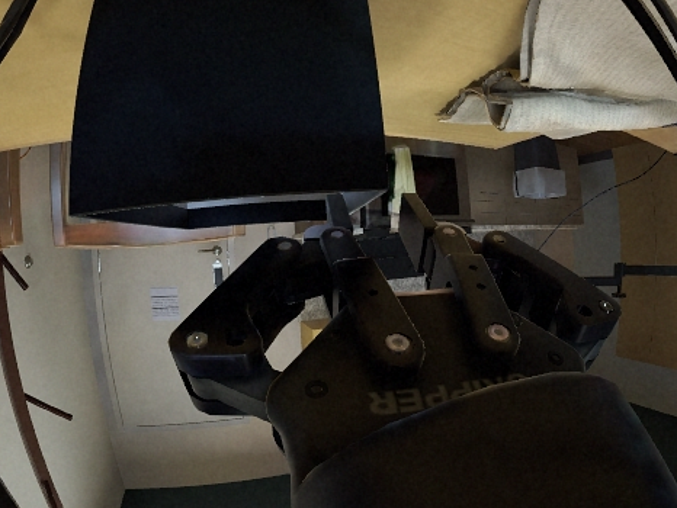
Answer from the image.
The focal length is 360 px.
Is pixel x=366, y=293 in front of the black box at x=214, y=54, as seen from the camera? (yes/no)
Yes.
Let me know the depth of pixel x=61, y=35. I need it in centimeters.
Roughly 13.2 cm.
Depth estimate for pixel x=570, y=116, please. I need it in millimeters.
Roughly 230 mm.
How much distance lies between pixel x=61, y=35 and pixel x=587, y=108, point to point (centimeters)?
Roughly 36.4 cm.
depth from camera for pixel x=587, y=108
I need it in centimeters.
Roughly 22.7 cm.
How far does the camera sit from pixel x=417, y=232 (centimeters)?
Roughly 14.6 cm.
